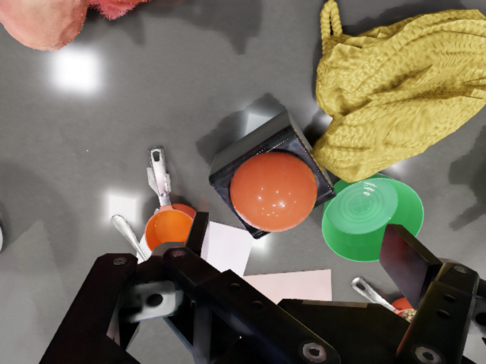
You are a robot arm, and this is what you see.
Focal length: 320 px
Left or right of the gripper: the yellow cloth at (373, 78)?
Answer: right
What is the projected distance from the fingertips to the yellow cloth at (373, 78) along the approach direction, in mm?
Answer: approx. 180 mm
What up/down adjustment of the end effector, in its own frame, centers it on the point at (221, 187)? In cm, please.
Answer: down 3.9 cm
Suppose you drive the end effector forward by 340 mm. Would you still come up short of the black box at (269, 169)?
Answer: nope
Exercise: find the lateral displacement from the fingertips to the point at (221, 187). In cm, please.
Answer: left 4.8 cm
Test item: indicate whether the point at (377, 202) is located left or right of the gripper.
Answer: right
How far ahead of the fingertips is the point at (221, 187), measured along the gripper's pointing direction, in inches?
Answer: approx. 6.7 in
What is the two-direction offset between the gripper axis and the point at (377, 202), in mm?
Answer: right 152 mm and down 85 mm
